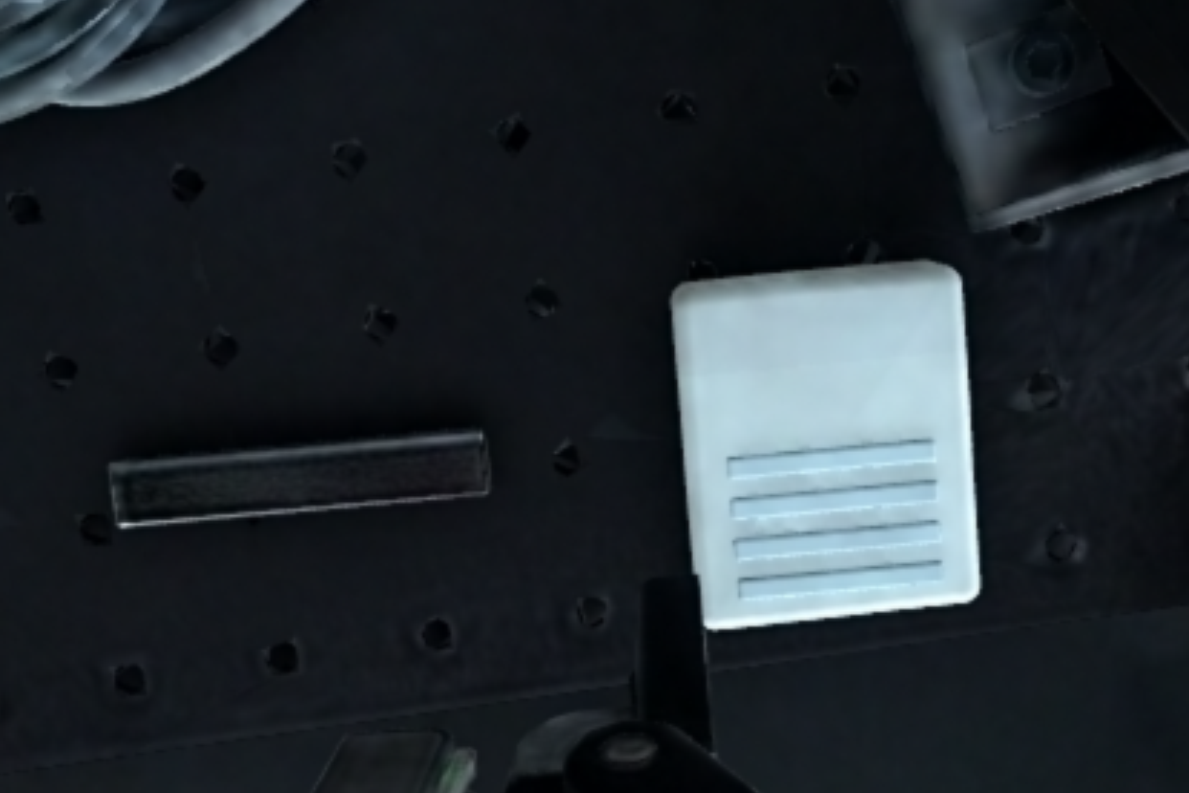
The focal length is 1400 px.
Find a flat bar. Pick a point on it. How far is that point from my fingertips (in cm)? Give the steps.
Where the fingertips would meet: at (977, 600), depth ≈ 17.1 cm
Flat bar: at (392, 478), depth ≈ 21.7 cm
Ahead = object depth - fingertip depth = 21.7 - 17.1 = 4.6 cm
Right of the fingertips ≈ -8.1 cm
Down from the fingertips ≈ -1.4 cm
Distance = sqrt(ahead^2 + right^2 + down^2) = sqrt(4.6^2 + (-8.1)^2 + (-1.4)^2) = 9.4 cm
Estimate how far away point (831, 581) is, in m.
0.203
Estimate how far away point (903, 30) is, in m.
0.210
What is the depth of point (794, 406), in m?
0.200
